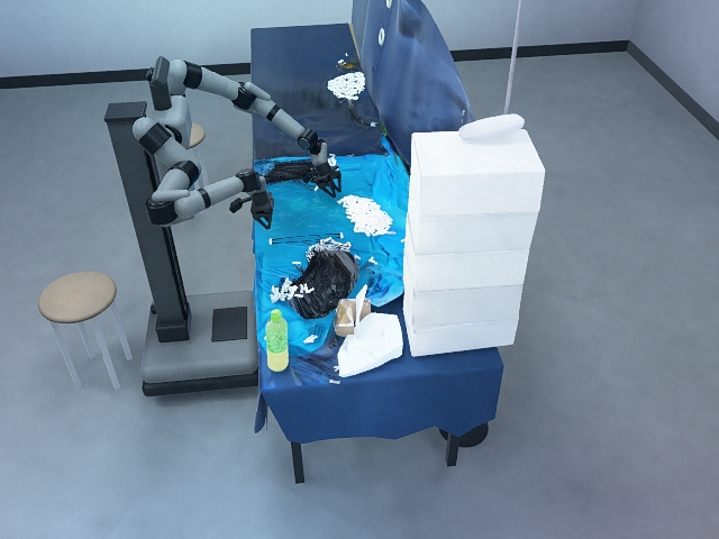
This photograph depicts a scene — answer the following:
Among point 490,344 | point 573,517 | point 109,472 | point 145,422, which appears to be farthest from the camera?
point 145,422

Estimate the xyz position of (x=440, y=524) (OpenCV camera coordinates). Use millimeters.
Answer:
(292, 917, 2538)

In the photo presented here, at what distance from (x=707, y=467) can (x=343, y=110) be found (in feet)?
7.17

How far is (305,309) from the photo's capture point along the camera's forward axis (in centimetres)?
228.8

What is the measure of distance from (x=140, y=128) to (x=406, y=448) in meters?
1.55

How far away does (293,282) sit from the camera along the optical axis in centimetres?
233.4

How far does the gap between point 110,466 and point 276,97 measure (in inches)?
73.90

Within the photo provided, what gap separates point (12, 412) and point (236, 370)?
96.1 cm

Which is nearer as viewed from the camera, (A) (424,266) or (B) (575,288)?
(A) (424,266)

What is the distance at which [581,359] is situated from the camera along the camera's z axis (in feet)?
10.32

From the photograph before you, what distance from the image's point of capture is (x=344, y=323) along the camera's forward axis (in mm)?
2196

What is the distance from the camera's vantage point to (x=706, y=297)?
11.347ft

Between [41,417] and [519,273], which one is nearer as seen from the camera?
[519,273]

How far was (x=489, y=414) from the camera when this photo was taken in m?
2.26

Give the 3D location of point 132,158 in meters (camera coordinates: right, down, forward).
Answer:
(-0.782, -0.380, 2.431)

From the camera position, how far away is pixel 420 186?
1791mm

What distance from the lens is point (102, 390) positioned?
3037 millimetres
